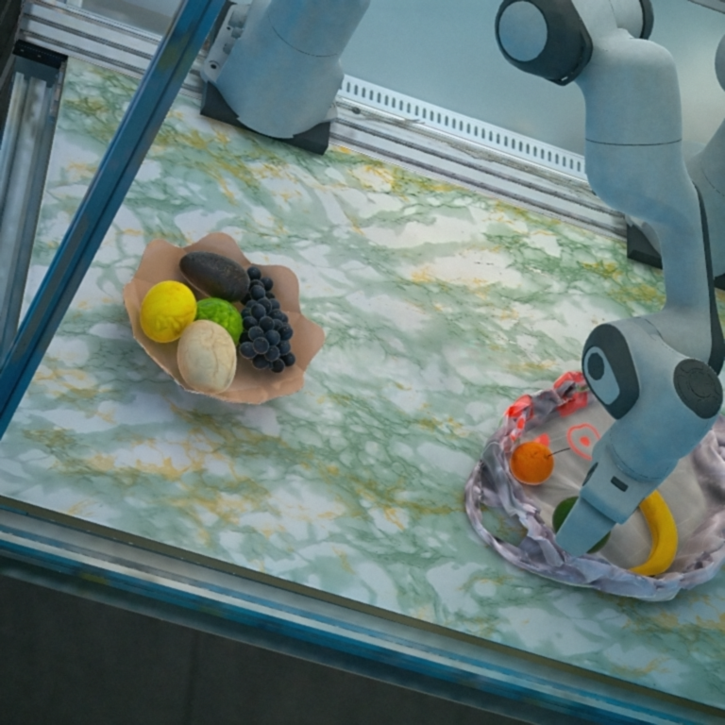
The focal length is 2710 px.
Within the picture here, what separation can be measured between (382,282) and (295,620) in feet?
1.743

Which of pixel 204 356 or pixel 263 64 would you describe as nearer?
pixel 204 356

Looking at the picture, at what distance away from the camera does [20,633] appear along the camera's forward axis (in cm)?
381.6

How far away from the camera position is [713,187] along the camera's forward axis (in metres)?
3.535

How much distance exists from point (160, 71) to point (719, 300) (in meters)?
1.409

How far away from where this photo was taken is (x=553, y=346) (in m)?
3.471

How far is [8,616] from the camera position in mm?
3825

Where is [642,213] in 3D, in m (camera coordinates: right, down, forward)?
(0.318, -0.169, 3.082)

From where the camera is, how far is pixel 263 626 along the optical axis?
3.083 m

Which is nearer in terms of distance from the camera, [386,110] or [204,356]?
[204,356]

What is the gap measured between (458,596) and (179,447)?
0.368m

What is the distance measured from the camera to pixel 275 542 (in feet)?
10.185

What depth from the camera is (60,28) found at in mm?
3457

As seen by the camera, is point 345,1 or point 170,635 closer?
point 345,1

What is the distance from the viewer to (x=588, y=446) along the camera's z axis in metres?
3.383

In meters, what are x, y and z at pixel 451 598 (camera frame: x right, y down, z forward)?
(0.104, 0.275, 3.158)

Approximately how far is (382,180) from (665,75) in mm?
591
